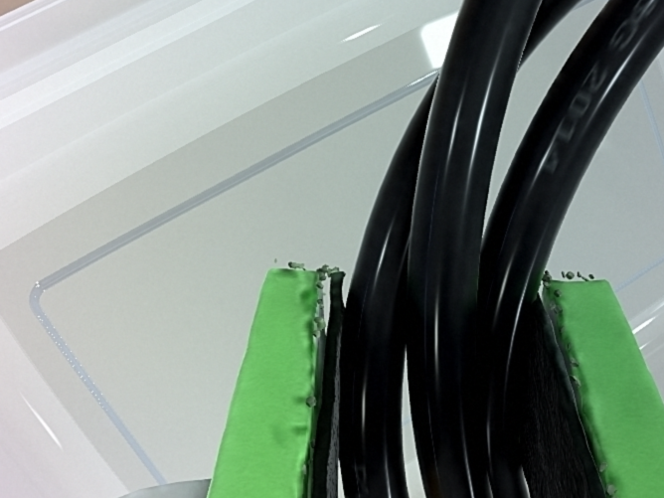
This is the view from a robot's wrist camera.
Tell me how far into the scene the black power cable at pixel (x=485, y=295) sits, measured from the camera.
2.7 inches
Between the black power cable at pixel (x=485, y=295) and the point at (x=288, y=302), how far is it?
0.8 inches
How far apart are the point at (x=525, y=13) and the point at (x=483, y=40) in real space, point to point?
0.2 inches
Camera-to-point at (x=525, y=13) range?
2.4 inches
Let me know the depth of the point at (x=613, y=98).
2.4 inches
